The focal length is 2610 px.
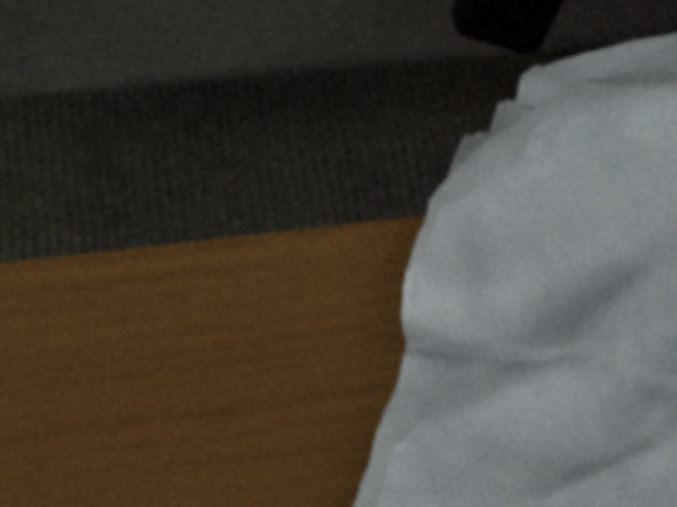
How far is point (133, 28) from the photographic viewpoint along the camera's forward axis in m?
1.283

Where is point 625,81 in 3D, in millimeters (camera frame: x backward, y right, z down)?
(-395, 43, -26)

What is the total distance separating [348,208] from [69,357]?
1035 millimetres

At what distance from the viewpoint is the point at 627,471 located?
34.8cm

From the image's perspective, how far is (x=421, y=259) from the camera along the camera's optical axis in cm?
36.6

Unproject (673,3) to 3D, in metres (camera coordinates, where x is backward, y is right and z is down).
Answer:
(-1.322, 0.170, -0.127)

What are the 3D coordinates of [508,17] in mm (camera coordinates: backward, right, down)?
(-583, 38, -53)

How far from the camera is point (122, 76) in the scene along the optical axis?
1.305 meters

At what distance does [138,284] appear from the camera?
377 millimetres

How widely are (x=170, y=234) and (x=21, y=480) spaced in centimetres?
103.6

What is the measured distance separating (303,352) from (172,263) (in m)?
0.026

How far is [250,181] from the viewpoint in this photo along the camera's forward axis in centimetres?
141.3

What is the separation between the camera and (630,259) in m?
0.378

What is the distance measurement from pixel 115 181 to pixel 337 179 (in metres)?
0.120

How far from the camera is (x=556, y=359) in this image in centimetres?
36.2

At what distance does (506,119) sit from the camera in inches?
16.67

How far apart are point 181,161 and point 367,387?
1.063 meters
